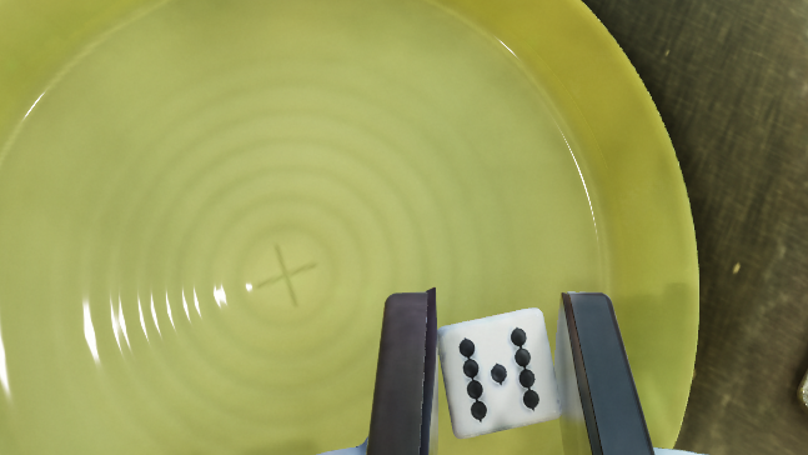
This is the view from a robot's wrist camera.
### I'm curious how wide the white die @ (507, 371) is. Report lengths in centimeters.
About 1.6 cm.

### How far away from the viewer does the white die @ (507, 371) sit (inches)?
4.5 in, roughly.

